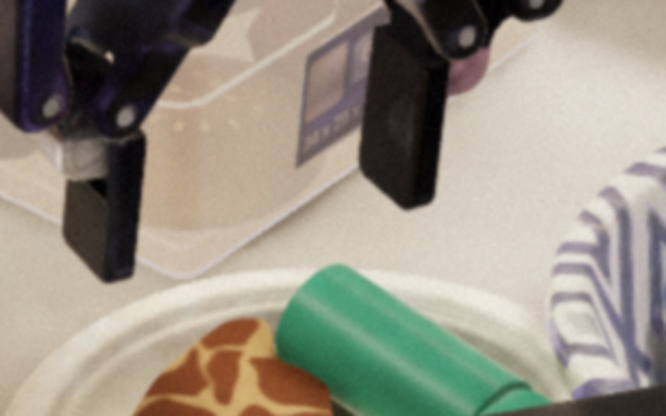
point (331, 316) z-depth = 96.0 centimetres
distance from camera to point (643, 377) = 97.5 centimetres
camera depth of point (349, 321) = 95.7 centimetres
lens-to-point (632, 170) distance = 99.4 centimetres
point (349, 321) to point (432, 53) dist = 11.3 centimetres
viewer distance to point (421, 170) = 87.6 centimetres
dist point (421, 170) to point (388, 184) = 1.3 centimetres
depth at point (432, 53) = 86.3 centimetres
